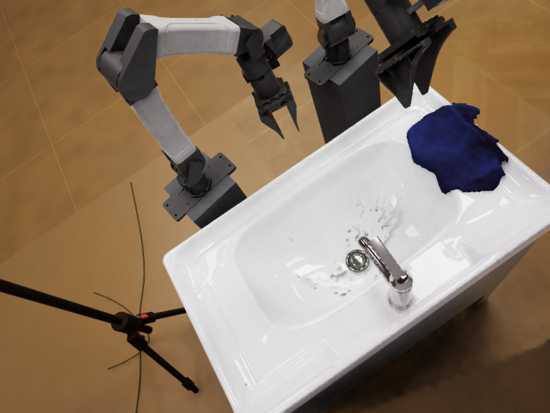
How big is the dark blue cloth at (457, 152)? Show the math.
Real size ≈ 21.7 cm
Edges: (432, 111), (481, 191)
Size in the image = √((481 - 432)² + (191 - 111)²) = 94 px
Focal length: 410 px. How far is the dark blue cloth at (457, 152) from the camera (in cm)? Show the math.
Distance = focal length · real size / size in the image = 410 · 21.7 / 94 = 94.6 cm
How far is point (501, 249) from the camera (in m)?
0.756
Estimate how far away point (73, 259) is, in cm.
199.3
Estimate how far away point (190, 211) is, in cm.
99.9
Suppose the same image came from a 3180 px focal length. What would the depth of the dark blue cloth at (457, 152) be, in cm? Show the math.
Distance = focal length · real size / size in the image = 3180 · 21.7 / 94 = 734.1 cm
